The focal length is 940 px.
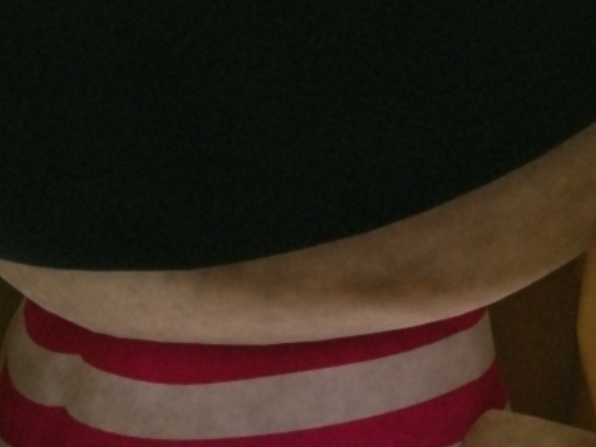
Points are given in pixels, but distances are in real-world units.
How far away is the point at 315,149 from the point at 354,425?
3.7 centimetres

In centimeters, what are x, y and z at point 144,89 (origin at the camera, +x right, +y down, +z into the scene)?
(-1.2, -1.1, 7.5)

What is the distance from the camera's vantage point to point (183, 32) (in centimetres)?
7.2

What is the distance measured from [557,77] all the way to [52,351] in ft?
0.218

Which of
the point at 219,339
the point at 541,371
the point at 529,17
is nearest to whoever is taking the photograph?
the point at 529,17

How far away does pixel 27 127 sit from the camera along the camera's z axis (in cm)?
8.2

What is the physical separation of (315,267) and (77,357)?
38 millimetres

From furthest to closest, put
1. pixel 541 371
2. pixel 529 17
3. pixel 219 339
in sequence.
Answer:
pixel 541 371
pixel 219 339
pixel 529 17

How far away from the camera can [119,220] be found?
0.082m

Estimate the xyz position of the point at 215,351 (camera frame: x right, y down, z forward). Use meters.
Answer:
(-0.009, 0.014, 0.101)

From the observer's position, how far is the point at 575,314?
181mm

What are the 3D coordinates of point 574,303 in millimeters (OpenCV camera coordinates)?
(53, 16, 181)

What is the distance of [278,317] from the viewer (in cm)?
9.1

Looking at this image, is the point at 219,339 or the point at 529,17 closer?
the point at 529,17

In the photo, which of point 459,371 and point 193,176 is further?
point 459,371

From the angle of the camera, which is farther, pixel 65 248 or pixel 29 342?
pixel 29 342

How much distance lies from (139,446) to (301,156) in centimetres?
4.2

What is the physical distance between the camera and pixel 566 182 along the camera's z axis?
0.268ft

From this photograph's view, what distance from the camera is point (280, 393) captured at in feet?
0.321

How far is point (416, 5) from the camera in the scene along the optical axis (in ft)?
0.234

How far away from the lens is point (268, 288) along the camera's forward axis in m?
0.086

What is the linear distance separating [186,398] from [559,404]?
10.7 centimetres
